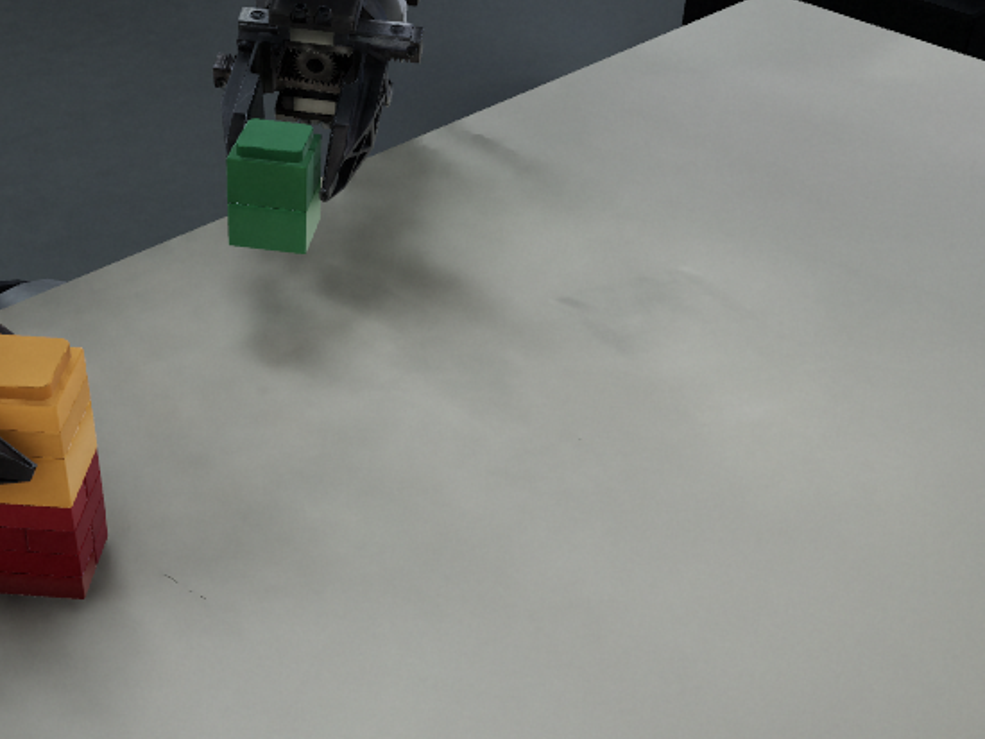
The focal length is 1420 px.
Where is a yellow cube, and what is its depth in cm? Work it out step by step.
Pixel: (47, 376)
Opposite edges: (23, 336), (23, 504)
Span in the image = 504 - 336 = 168 px
True span: about 5.1 cm
Distance from the camera = focal length * true span / span in the image = 1420 * 5.1 / 168 = 43.1 cm
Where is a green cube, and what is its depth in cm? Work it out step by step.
Pixel: (283, 222)
Opposite edges: (271, 250), (274, 122)
Span in the image = sqrt((274 - 271)^2 + (250 - 122)^2) = 128 px
True span: about 5.1 cm
Distance from the camera = focal length * true span / span in the image = 1420 * 5.1 / 128 = 56.6 cm
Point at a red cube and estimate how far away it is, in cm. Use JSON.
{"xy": [33, 535], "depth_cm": 44.3}
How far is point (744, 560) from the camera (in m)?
0.484
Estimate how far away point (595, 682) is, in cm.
43.7
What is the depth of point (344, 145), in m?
0.572
